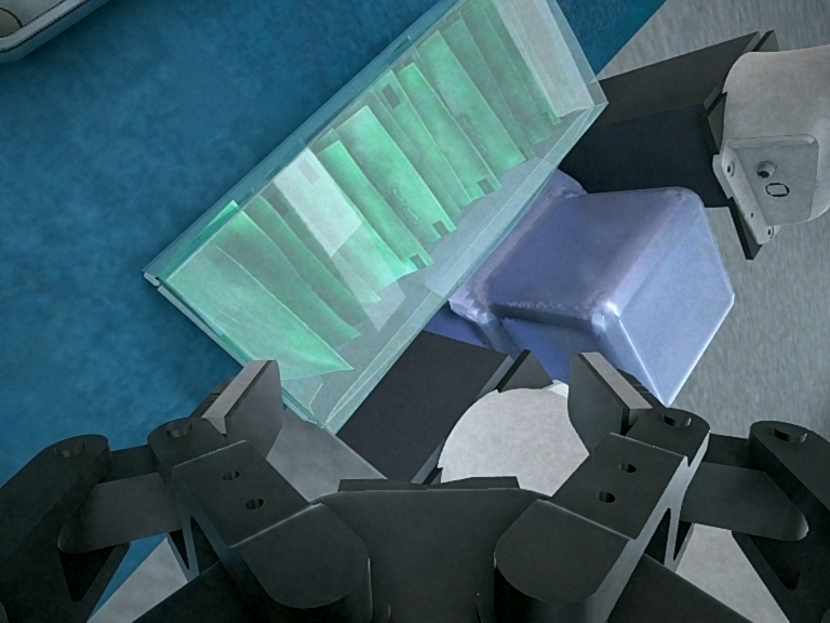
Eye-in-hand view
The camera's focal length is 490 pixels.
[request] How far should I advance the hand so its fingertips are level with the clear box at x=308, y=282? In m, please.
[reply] 0.057 meters.
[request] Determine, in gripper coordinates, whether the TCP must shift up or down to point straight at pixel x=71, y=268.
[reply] Up.
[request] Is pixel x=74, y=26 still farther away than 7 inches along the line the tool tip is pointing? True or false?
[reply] False.
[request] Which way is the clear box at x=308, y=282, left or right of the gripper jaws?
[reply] Left.
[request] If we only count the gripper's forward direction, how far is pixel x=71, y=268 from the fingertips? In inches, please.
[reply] 3.8 inches.
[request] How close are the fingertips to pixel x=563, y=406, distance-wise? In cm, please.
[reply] 27.4 centimeters.
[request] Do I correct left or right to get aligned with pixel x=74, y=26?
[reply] Left.
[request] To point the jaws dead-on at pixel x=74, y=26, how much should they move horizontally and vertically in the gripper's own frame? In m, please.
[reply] Left 0.164 meters, up 0.126 meters.
